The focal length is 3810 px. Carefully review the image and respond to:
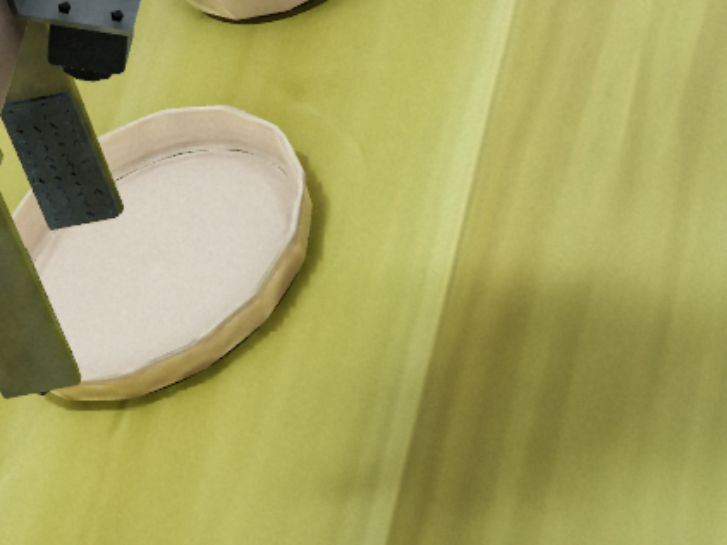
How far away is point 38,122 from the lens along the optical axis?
1236 mm

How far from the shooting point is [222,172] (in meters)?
1.50

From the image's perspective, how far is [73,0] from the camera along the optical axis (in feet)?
3.79

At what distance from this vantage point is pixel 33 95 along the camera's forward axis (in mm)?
1232

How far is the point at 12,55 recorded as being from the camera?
3.754 feet

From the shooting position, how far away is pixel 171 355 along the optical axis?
141.3 cm

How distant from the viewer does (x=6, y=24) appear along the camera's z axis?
114.3 centimetres

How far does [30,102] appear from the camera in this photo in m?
1.23
